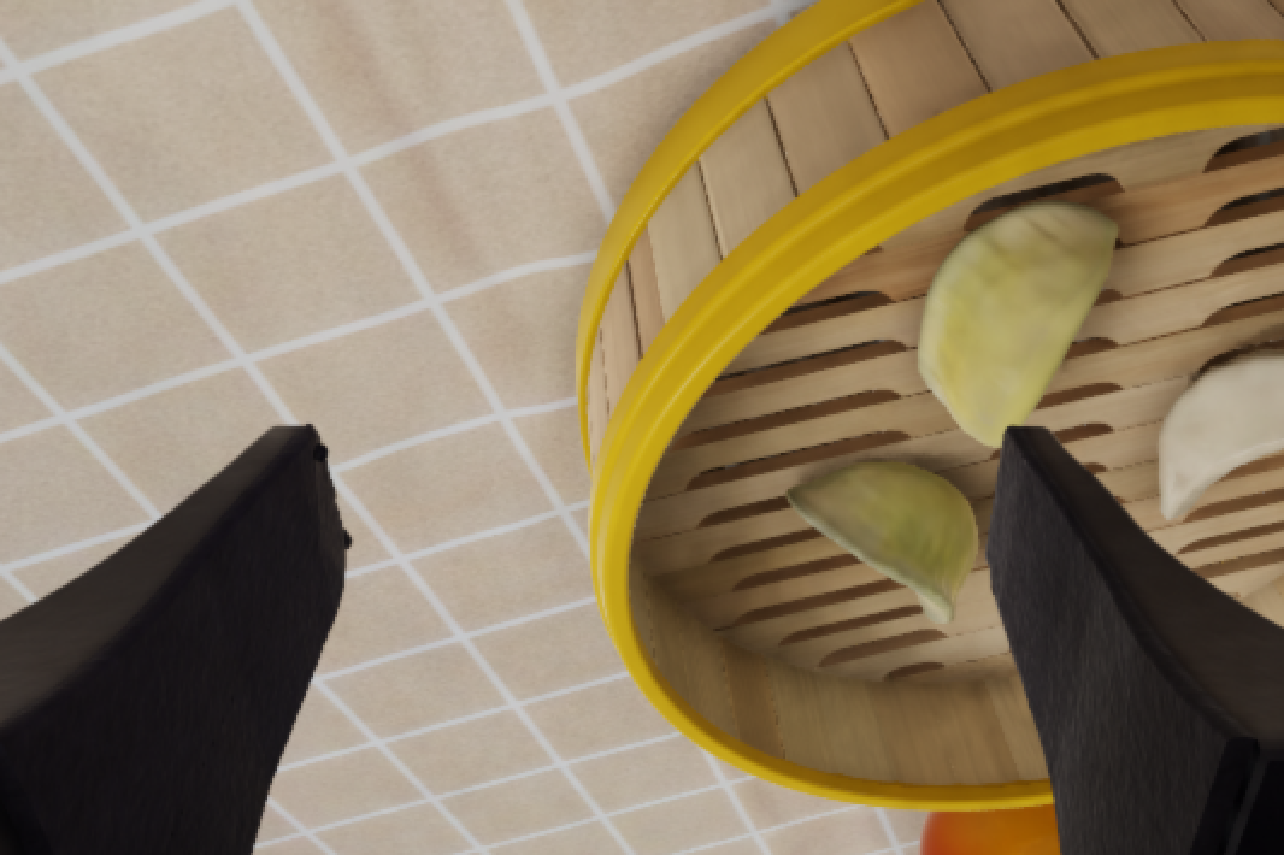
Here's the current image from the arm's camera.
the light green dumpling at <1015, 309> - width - 3.1 centimeters
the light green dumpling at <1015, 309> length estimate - 4.8 centimeters
